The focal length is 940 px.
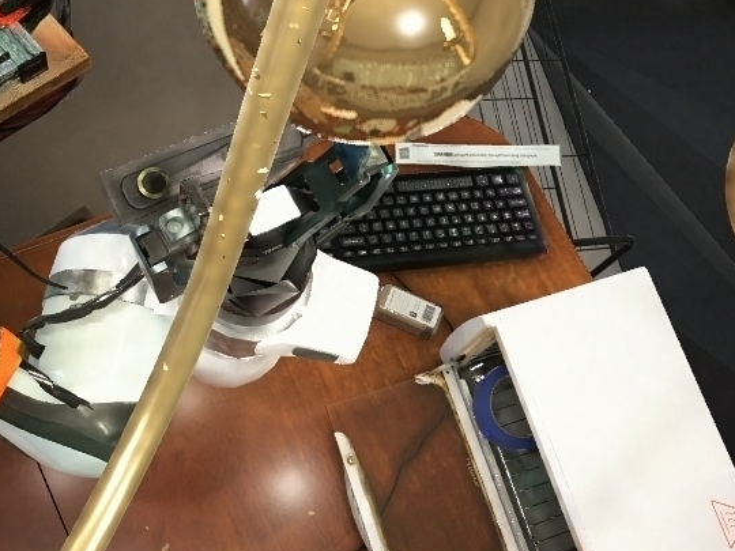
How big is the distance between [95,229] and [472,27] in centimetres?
45.3

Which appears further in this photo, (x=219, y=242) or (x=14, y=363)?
(x=14, y=363)

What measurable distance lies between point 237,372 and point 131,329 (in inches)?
3.29

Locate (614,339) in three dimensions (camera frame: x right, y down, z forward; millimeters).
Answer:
(286, 74, 1078)

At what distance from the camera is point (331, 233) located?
627 millimetres

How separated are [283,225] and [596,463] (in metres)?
0.617

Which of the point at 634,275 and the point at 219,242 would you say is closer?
the point at 219,242

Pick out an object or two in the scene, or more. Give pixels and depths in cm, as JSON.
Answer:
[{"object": "shoe rack", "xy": [606, 241], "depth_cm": 176.5}, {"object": "white strip", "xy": [445, 153], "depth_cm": 134.0}]

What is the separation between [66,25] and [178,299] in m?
0.774

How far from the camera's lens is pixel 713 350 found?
2.237 metres

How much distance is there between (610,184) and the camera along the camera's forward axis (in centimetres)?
233.8

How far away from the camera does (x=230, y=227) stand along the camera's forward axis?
21.4 cm

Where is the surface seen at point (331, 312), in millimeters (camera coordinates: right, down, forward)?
(-24, 24, 628)

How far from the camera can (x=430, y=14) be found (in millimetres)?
281

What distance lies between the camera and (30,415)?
0.598 metres

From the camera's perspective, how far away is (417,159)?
133.1cm

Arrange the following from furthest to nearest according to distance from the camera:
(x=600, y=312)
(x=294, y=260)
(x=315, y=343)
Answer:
(x=600, y=312) > (x=315, y=343) > (x=294, y=260)

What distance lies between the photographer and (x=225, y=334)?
1.993ft
